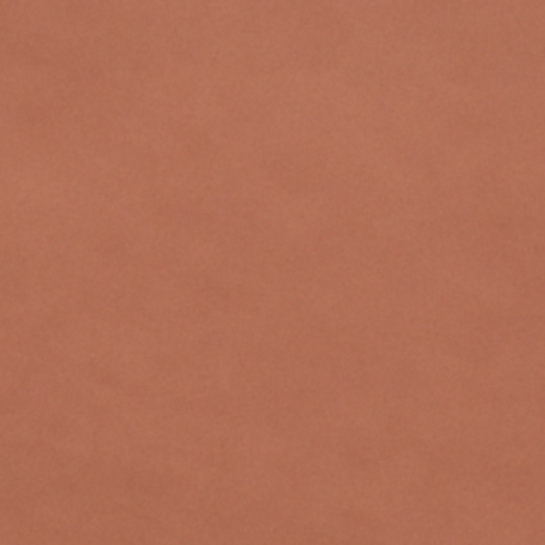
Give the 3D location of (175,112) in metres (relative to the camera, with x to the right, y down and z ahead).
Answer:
(-0.018, -0.030, 0.361)

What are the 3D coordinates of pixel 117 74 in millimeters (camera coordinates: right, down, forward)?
(-29, -37, 358)

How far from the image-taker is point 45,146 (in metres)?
0.376

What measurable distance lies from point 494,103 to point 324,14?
3.4cm

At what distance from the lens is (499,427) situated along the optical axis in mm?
405

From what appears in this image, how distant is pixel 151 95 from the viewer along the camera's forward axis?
1.180ft

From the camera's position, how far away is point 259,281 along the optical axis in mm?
389

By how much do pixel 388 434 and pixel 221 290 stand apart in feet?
0.171

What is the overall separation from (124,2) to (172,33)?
10 mm

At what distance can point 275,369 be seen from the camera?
40.7 centimetres

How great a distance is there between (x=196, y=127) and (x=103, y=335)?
6.8cm

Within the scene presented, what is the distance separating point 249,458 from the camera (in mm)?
432

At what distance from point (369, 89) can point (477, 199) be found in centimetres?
3.1

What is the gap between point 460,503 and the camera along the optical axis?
426mm

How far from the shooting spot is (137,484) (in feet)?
1.470

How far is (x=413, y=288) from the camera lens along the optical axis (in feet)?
1.248

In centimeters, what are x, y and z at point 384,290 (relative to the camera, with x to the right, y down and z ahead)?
(2.3, 0.4, 38.2)
